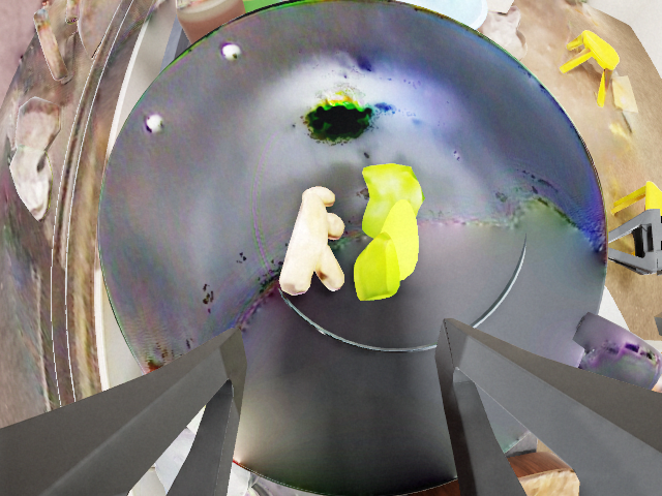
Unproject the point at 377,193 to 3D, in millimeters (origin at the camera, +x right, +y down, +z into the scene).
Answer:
(40, -47, 273)

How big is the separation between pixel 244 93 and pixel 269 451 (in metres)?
0.269

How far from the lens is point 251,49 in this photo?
0.230 m

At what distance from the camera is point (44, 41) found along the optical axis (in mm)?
286

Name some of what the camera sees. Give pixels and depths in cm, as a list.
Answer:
- lettuce leaf (381, 182): 27.6 cm
- ginger root (305, 236): 23.9 cm

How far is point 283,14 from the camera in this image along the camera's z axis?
221 millimetres

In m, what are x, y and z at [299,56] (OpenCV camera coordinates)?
(-0.028, -0.169, 0.247)

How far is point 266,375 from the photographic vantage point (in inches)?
8.19

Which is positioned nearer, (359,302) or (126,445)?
(126,445)

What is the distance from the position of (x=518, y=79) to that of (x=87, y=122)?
50.3cm

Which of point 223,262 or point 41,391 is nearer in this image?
point 223,262

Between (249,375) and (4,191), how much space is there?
1.720 ft

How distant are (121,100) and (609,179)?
1.974 meters

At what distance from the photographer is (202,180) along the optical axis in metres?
0.240

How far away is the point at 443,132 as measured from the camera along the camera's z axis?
26.6 cm

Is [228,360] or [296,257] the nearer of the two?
[228,360]

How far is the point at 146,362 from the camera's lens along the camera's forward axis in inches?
6.53

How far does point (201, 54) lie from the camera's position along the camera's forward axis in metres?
0.212
